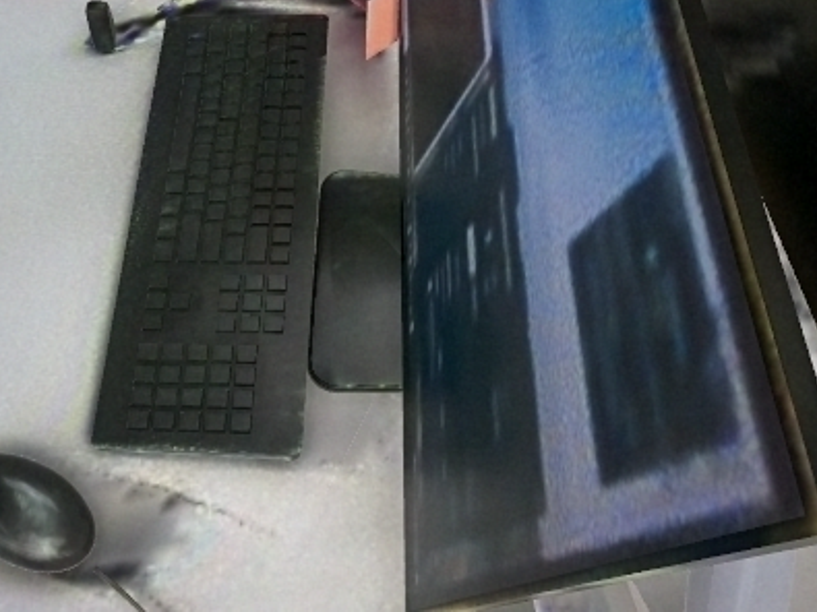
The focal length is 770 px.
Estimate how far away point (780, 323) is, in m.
0.234
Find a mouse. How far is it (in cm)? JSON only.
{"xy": [25, 530], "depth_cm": 50.1}
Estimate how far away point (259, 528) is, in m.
0.558
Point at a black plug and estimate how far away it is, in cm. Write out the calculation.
Location: (104, 38)
Edge pixels: (95, 0), (107, 49)
Apparent size = sqrt((107 - 95)^2 + (49 - 0)^2) = 50 px
True size ≈ 4.7 cm
Depth = focal length * true size / apparent size = 770 * 4.7 / 50 = 72.4 cm
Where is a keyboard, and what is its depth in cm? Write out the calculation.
Location: (240, 224)
Edge pixels: (128, 227), (314, 239)
Apparent size = sqrt((314 - 128)^2 + (239 - 227)^2) = 186 px
True size ≈ 15.6 cm
Depth = focal length * true size / apparent size = 770 * 15.6 / 186 = 64.6 cm
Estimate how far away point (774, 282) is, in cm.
24.2
